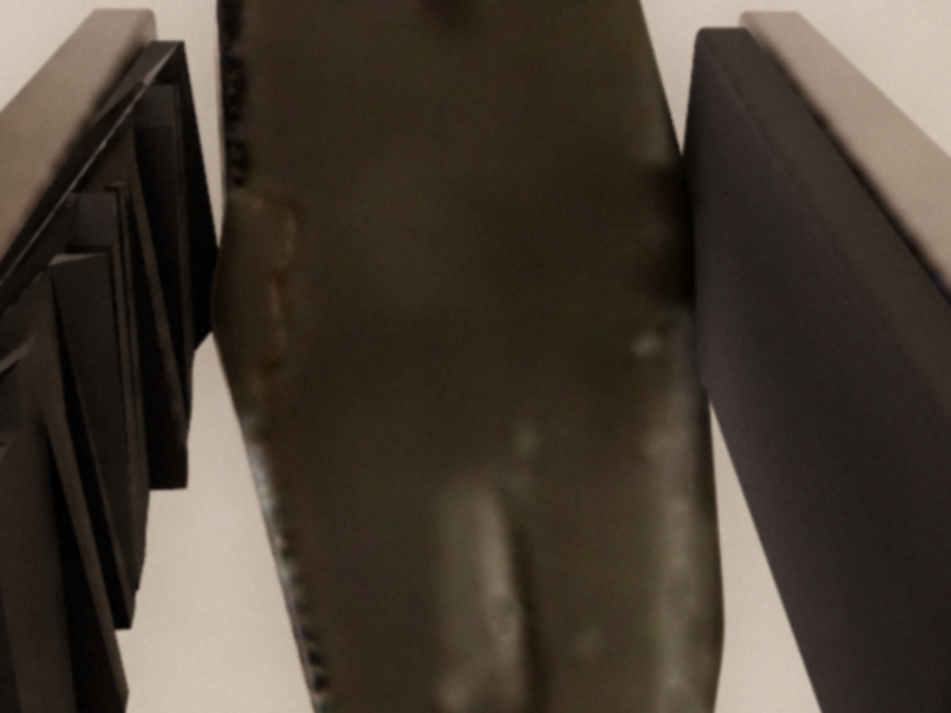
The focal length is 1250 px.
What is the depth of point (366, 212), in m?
0.075
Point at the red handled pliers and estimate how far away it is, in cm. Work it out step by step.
Location: (470, 596)
Opposite edges: (211, 293), (694, 218)
Size in pixels = √((694 - 211)² + (293 - 218)²) = 489 px
Real size ≈ 3.0 cm
Distance = focal length × real size / size in pixels = 1250 × 3.0 / 489 = 7.7 cm
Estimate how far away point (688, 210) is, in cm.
8.0
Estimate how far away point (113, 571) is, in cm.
5.6
